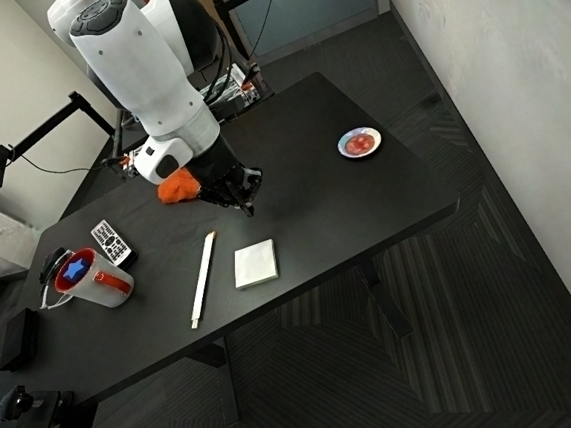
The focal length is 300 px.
Of the black rectangular block at 24,327 and pixel 55,240, which is a longer way from the camera?
=> Between pixel 55,240 and the black rectangular block at 24,327, the one that lies farther from the camera is pixel 55,240.
Does the white remote control at 117,251 lie farther from the camera than the black table clamp at 40,406? (Y/N)
=> Y.
Pixel 134,125 or the clear safety glasses at 54,270, which one's closer?
=> Between pixel 134,125 and the clear safety glasses at 54,270, the nearer to the camera turns out to be the clear safety glasses at 54,270.
Farther one, pixel 205,323 or pixel 320,336?
=> Of pixel 205,323 and pixel 320,336, the one sitting further away is pixel 320,336.
